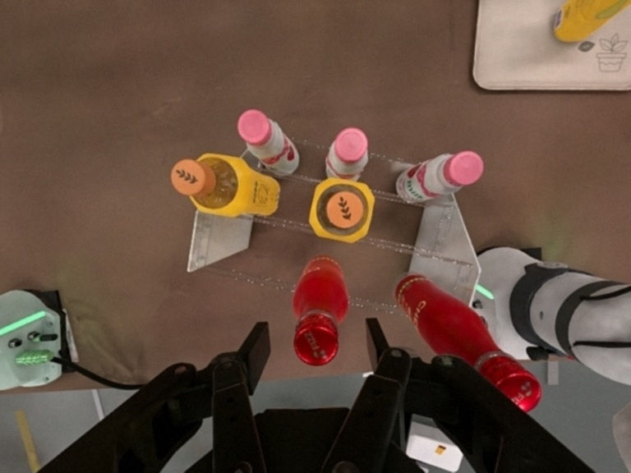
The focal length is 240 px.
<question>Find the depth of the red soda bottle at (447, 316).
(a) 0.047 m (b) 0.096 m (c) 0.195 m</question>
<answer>c</answer>
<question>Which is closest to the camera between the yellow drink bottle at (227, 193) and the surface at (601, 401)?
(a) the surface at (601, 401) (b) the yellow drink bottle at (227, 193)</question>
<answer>b</answer>
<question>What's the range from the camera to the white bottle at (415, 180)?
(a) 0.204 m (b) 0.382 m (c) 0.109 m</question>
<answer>b</answer>
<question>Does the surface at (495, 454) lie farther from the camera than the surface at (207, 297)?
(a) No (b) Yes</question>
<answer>a</answer>
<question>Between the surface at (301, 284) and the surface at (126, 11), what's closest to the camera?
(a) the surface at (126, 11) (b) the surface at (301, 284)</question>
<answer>b</answer>
